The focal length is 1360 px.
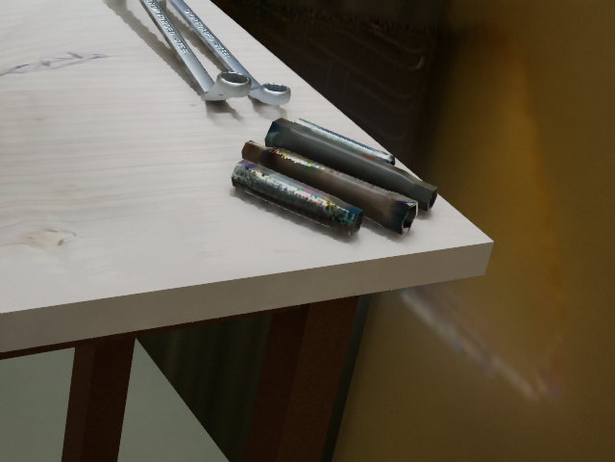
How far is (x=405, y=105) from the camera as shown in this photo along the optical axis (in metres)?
1.37

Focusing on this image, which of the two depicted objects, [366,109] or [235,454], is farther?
[235,454]

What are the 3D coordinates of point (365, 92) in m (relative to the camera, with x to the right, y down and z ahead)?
(0.061, -0.144, 1.426)

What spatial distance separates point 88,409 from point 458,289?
0.38 meters

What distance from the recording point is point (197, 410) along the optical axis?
1847mm

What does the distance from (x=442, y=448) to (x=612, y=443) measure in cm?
25.0

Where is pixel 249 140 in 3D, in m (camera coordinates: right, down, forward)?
(-0.040, -0.062, 0.932)

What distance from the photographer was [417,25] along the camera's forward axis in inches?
52.68

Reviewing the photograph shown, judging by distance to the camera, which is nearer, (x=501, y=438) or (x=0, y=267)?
(x=0, y=267)

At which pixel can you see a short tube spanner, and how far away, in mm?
[297, 191], 841 mm

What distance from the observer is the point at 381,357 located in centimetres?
147.4

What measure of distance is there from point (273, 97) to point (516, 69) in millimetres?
349

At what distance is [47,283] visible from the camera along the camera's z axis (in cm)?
73.2

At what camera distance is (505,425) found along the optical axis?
130.9cm

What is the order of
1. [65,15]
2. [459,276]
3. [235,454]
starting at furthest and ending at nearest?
[235,454], [65,15], [459,276]

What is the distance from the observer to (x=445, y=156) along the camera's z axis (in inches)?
52.77

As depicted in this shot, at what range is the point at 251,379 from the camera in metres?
1.71

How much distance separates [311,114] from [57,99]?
18.3 centimetres

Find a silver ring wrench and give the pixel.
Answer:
(225, 86)
